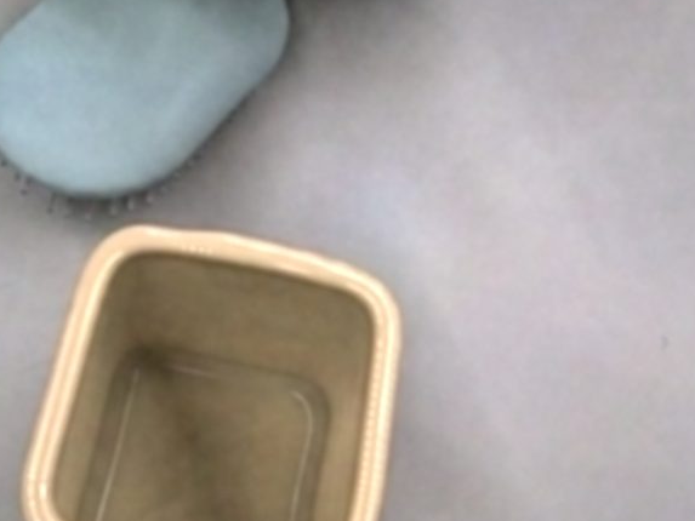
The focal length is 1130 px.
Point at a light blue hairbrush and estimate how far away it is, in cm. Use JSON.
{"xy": [102, 92], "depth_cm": 35.3}
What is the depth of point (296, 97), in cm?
41.8
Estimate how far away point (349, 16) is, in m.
0.436
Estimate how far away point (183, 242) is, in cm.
27.6
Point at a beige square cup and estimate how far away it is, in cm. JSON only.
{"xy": [229, 447], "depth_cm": 35.7}
